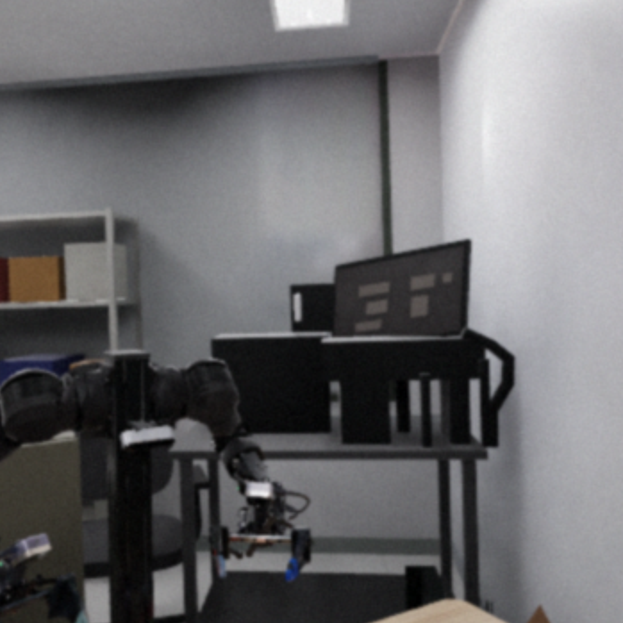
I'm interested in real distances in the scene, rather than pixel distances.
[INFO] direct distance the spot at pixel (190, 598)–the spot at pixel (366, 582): 75 centimetres
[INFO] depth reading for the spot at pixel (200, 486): 242 centimetres
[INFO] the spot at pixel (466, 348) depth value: 221 centimetres
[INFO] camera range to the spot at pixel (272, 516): 107 centimetres
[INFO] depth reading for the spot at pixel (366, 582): 264 centimetres
